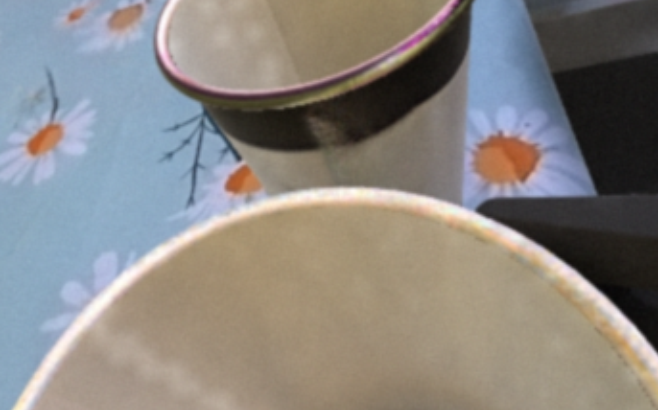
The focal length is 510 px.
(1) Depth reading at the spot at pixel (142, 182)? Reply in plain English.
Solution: The depth of the spot at pixel (142, 182) is 234 millimetres.
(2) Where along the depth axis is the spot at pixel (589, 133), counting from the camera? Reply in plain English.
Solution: The spot at pixel (589, 133) is at a depth of 568 millimetres.
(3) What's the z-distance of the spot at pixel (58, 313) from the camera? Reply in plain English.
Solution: Along the camera's viewing axis, the spot at pixel (58, 313) is 198 millimetres out.
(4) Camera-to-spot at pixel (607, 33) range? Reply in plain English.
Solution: The distance from the camera to the spot at pixel (607, 33) is 665 millimetres.
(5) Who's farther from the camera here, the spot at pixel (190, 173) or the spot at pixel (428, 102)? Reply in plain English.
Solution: Between the spot at pixel (190, 173) and the spot at pixel (428, 102), the object deeper in the scene is the spot at pixel (190, 173).
